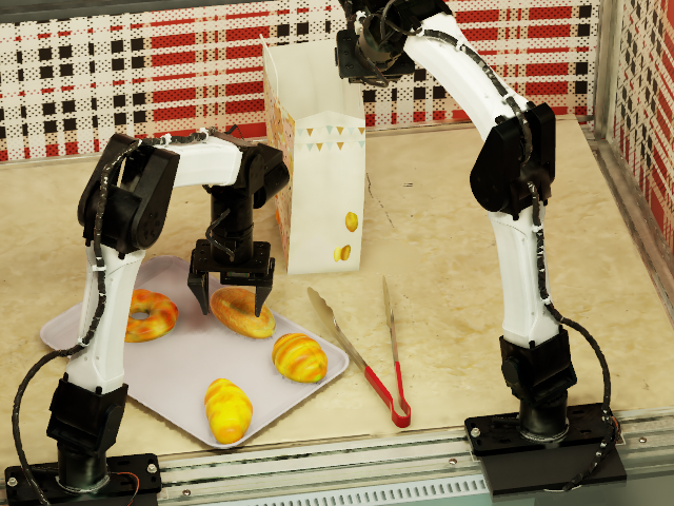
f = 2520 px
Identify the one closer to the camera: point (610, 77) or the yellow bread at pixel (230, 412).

the yellow bread at pixel (230, 412)

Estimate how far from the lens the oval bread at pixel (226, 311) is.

3.54 meters

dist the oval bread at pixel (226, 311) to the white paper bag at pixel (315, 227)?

0.19 meters

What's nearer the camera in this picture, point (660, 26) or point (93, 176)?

point (93, 176)

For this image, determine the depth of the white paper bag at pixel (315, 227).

3.62 meters

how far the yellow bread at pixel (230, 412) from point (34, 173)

0.69 meters

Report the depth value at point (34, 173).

3.87 meters

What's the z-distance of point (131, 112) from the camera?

3.94 meters

